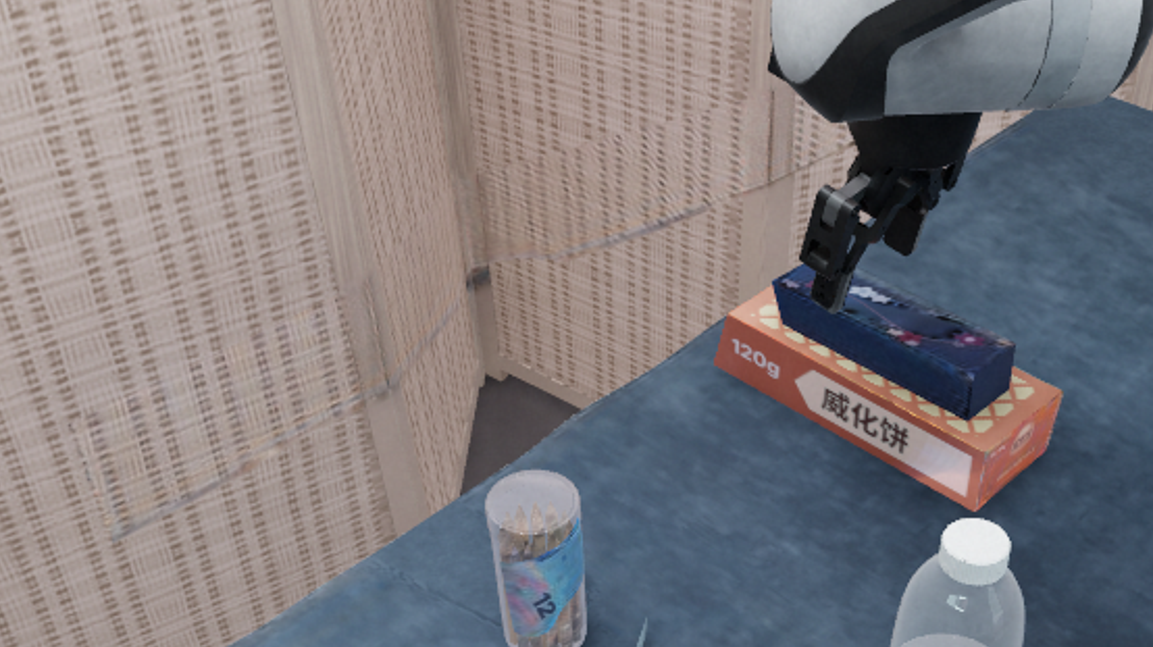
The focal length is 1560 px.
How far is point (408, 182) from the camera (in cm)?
185.2
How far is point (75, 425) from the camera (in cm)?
158.1
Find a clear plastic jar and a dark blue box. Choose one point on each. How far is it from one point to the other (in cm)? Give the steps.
Clear plastic jar: pixel (550, 606), depth ≈ 94.2 cm
Dark blue box: pixel (947, 363), depth ≈ 103.4 cm
Offset in the image plane ≈ 30.4 cm
Depth offset = 103.4 - 94.2 = 9.2 cm
Distance = √(offset in the image plane² + depth offset²) = √(30.4² + 9.2²) = 31.8 cm
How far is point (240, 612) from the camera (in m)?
1.843
